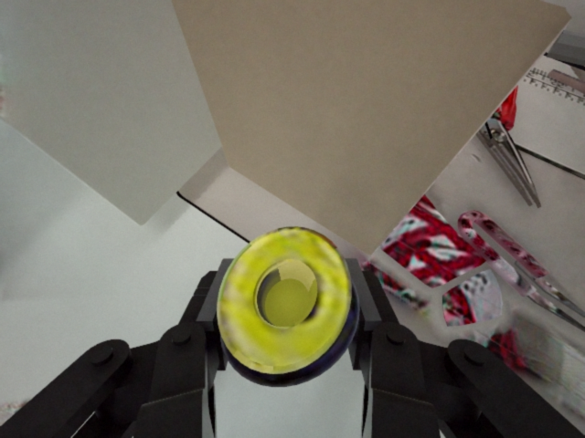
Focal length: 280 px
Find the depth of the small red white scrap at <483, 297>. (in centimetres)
17.2 cm
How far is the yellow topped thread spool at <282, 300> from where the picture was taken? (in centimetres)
9.3 cm
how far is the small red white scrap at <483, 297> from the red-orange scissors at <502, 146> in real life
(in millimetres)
117 mm
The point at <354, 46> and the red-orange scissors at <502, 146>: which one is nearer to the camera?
the point at <354, 46>
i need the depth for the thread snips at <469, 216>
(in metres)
0.185 m
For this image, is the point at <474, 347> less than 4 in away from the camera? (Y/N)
Y
